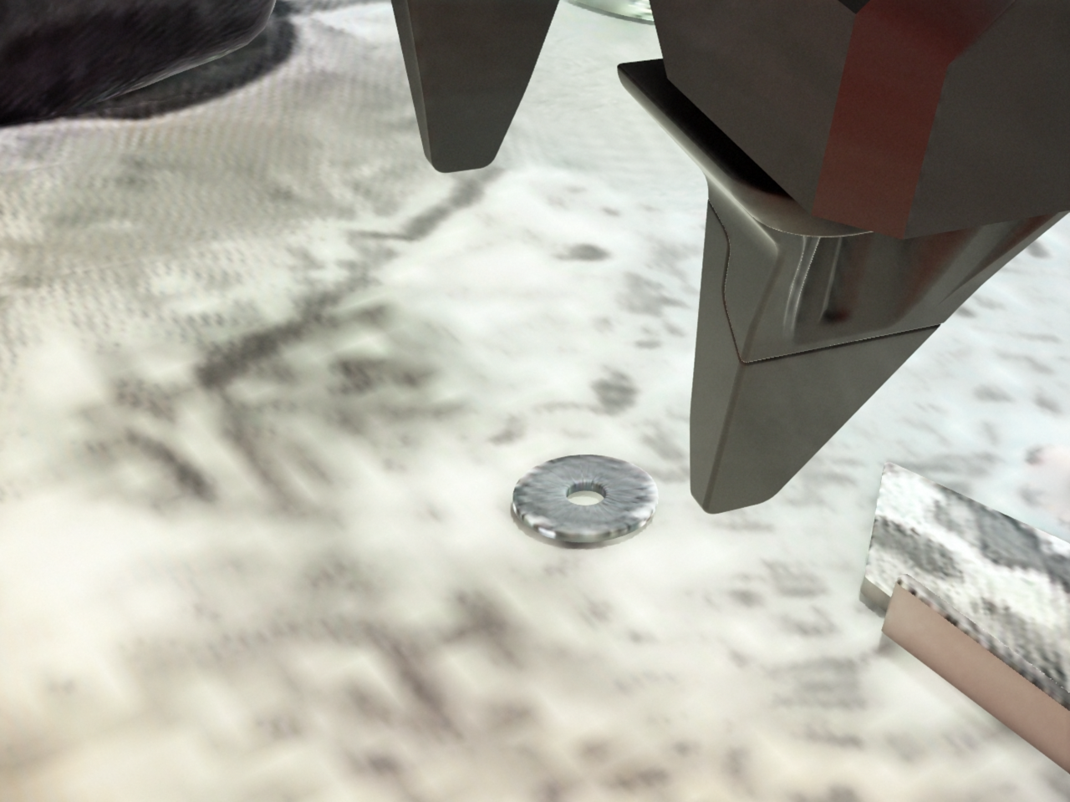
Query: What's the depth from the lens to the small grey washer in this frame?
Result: around 0.300 m
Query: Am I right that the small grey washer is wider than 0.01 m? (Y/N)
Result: Y
